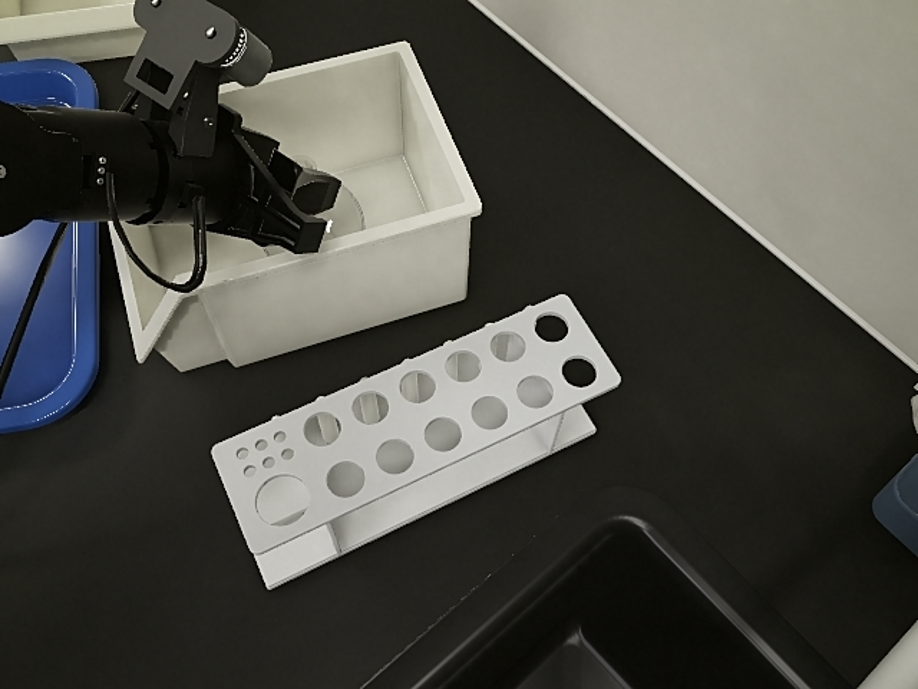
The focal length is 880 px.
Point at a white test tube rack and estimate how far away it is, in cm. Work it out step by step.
Pixel: (320, 488)
Endpoints: (238, 519), (602, 347)
Size in pixels = sqrt((602 - 238)^2 + (519 - 347)^2) = 403 px
True size ≈ 23.7 cm
Depth = focal length * true size / size in pixels = 880 * 23.7 / 403 = 51.8 cm
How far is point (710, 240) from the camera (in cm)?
69.5
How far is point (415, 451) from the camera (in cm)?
51.0
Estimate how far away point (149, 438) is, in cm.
60.8
